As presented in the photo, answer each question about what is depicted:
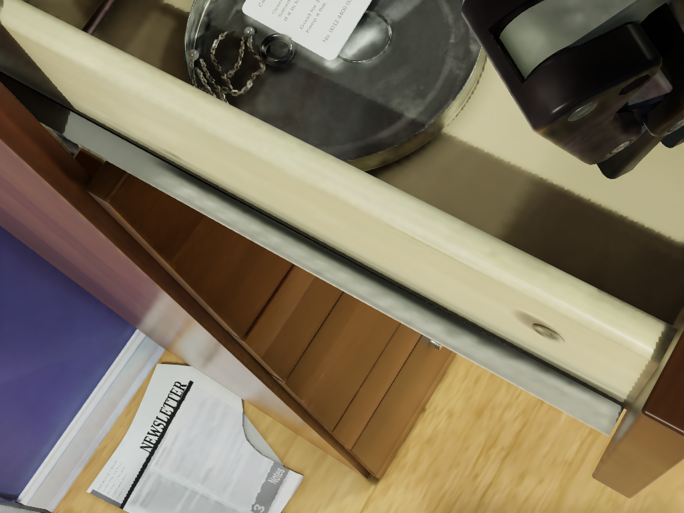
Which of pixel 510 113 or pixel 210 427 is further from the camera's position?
pixel 210 427

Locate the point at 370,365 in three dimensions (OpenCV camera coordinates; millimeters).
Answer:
(30, 114, 928)

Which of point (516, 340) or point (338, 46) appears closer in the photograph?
point (516, 340)

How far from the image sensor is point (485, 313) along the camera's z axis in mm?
300

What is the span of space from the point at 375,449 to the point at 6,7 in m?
0.912

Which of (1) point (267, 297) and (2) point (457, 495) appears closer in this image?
(1) point (267, 297)

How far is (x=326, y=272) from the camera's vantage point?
13.12 inches

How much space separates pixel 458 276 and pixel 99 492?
116.8cm

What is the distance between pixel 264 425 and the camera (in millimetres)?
1339

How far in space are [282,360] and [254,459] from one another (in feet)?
2.200

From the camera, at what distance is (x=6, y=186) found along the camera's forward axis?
50.7 centimetres

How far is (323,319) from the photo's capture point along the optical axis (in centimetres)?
72.5

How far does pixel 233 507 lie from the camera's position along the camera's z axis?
129.2 centimetres

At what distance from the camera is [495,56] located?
0.148 meters

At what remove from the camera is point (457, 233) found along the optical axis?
0.870ft

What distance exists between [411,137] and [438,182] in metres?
0.022

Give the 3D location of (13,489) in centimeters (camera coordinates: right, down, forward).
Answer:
(-46.4, 33.0, 125.0)
